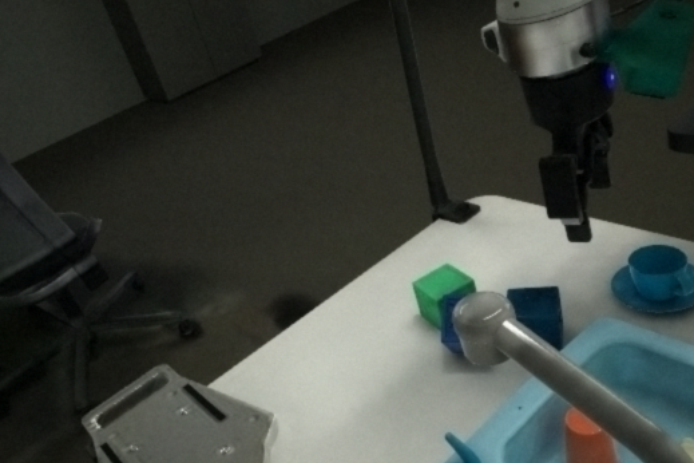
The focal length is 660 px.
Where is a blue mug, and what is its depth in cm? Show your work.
Pixel: (669, 264)
Endpoints: (654, 245), (667, 299)
Apparent size = √((667 − 654)² + (299 − 245)²) = 56 px
Actual size ≈ 6.4 cm
Distance = focal length × actual size / apparent size = 660 × 6.4 / 56 = 75.4 cm
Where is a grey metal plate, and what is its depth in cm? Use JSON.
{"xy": [187, 444], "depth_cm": 71.5}
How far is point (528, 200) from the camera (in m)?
2.44
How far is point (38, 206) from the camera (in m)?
1.87
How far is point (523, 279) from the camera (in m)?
0.83
